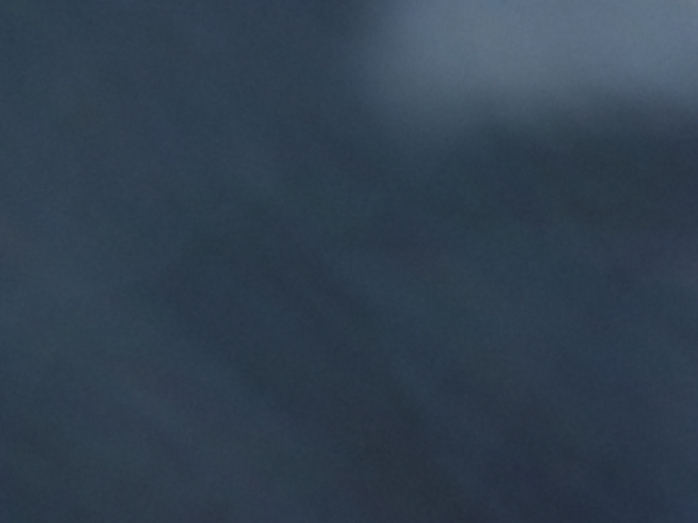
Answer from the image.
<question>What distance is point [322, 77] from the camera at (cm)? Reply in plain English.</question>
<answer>The z-distance from the camera to point [322, 77] is 8.7 centimeters.</answer>
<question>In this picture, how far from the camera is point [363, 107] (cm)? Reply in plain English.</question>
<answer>The photo places point [363, 107] at a depth of 8.6 centimeters.</answer>
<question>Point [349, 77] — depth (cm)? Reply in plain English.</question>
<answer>The distance between the lens and point [349, 77] is 8.7 centimeters.</answer>
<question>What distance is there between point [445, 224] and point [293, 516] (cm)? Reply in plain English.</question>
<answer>The Euclidean distance from point [445, 224] to point [293, 516] measures 1.7 centimeters.</answer>
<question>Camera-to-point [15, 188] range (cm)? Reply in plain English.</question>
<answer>The estimated depth of point [15, 188] from the camera is 8.6 centimeters.</answer>
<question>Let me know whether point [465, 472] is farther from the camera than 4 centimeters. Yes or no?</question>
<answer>yes</answer>
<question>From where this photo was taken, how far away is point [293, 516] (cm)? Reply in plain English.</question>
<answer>From the viewpoint of this photo, point [293, 516] is 8.0 centimeters away.</answer>
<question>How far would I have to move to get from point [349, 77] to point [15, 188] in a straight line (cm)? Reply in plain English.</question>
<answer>A string stretched from point [349, 77] to point [15, 188] would measure 1.9 centimeters.</answer>
